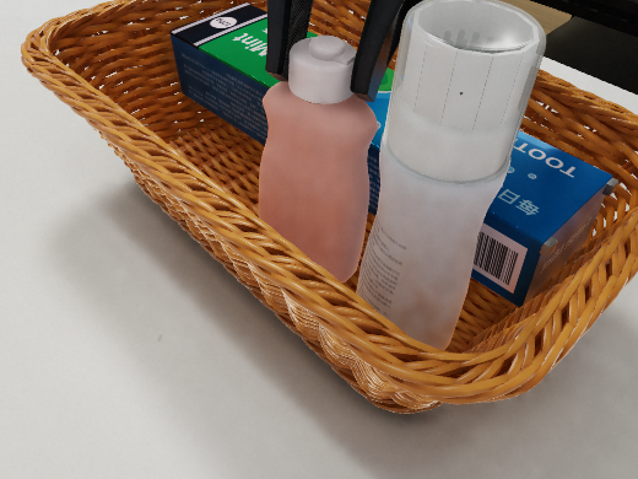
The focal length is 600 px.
Tell me the distance between the white bottle near [441, 235] and the point at [577, 136]. Round it.

Around 13 cm

Could you estimate how far the white bottle near [441, 235] is from the camera? Round it.

Around 21 cm

the camera and the point at [269, 274] more than 10 cm apart? Yes or no?

Yes

